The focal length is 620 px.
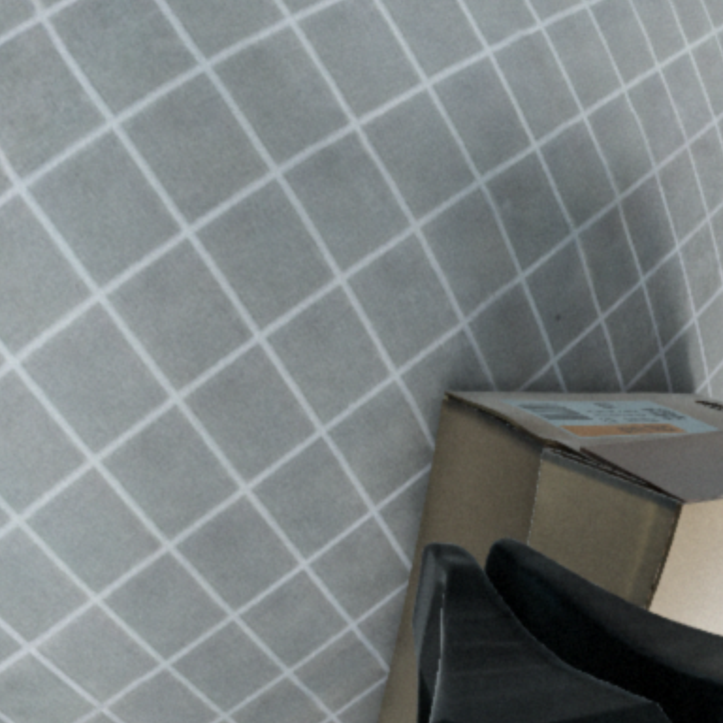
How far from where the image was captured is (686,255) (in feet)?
1.09

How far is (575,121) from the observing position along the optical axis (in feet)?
0.91

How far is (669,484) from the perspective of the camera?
0.16 meters

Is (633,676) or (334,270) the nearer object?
(633,676)

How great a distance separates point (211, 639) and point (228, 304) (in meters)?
0.15

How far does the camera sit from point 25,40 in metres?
0.17

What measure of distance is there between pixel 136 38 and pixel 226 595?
0.22 m

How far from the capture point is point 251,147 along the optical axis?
0.701 feet

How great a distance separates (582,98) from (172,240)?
0.21 m

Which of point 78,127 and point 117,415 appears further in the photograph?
point 117,415

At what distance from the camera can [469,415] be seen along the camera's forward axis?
252mm

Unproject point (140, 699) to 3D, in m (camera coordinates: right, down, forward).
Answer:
(-0.097, 0.153, 0.237)

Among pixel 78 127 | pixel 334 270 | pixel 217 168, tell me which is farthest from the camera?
pixel 334 270

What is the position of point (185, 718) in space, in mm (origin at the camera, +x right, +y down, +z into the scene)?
(-79, 168, 249)

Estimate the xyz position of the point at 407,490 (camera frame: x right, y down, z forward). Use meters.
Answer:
(0.021, 0.057, 0.274)

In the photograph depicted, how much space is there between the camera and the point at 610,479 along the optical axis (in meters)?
0.17

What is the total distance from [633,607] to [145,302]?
0.18m

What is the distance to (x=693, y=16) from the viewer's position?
307 millimetres

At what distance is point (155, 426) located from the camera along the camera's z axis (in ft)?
0.71

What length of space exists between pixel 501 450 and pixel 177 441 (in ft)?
0.40

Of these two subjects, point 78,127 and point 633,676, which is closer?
point 633,676

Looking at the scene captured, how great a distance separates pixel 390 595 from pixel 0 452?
7.44 inches

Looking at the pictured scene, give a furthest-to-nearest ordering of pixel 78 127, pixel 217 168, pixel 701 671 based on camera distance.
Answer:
pixel 217 168, pixel 78 127, pixel 701 671
